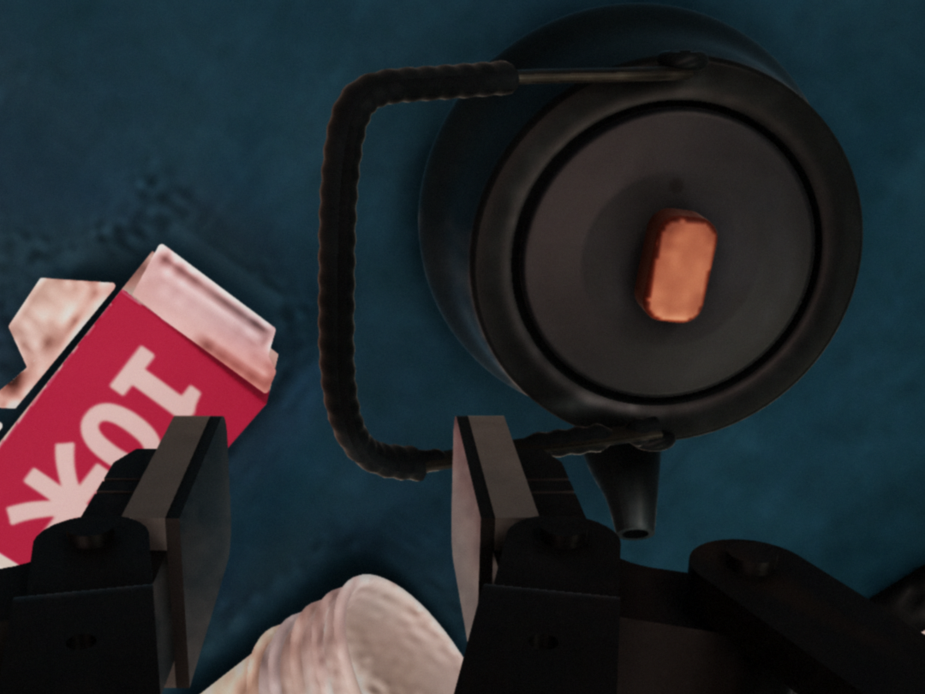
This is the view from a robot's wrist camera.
Would you say pixel (833, 332) is left or right of the gripper?
Right
For this frame, decide whether the end effector is aligned with pixel (165, 401) to within 30 mm. Yes or no?
No
Which way and how far, on each of its three axes, should the hand travel to reach pixel (375, 590)?
Right: 5 mm, down: 85 mm and forward: 130 mm
If the end effector travels 60 mm straight along where it's pointed, does it stop short of pixel (165, 401)? Yes or no?
Yes
Let me know the depth of pixel (833, 332).
Around 244 mm
